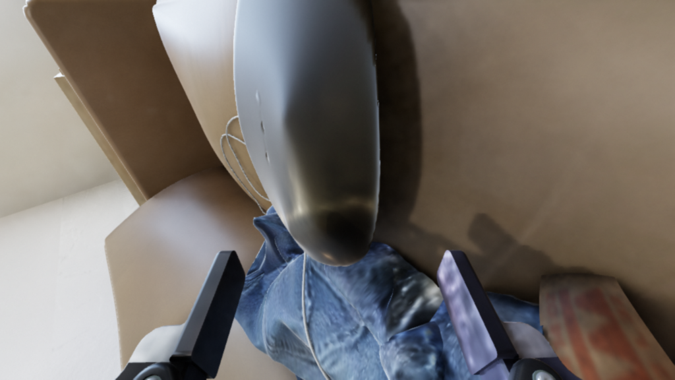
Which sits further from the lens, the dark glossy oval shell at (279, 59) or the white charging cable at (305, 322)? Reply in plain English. Seen from the camera, of the white charging cable at (305, 322) and the dark glossy oval shell at (279, 59) the further one is the white charging cable.
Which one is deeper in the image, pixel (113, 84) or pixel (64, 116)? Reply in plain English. Of pixel (64, 116) and pixel (113, 84), the one farther from the camera is pixel (64, 116).
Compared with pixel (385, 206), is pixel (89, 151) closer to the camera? nope
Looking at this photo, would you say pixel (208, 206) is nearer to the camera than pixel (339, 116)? nope
